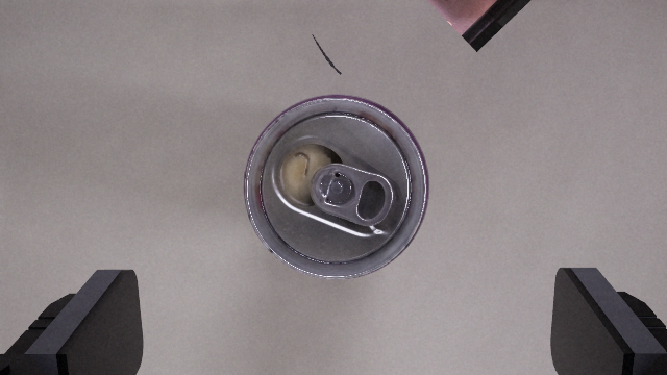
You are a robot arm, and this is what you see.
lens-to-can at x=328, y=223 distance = 21.4cm
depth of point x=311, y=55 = 36.4cm
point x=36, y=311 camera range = 37.4cm
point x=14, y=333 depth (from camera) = 37.5cm
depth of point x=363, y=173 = 21.0cm
